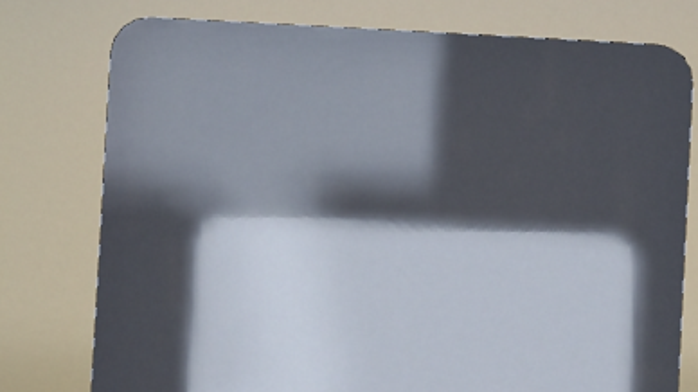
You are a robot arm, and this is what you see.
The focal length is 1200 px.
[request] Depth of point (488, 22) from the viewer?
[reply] about 9.5 centimeters
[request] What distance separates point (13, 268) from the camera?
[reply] about 9.5 centimeters
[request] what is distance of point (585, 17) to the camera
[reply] about 9.5 centimeters
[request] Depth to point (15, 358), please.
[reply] about 9.5 centimeters
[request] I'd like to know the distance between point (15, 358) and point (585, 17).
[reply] about 5.3 centimeters
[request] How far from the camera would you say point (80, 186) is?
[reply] about 9.6 centimeters
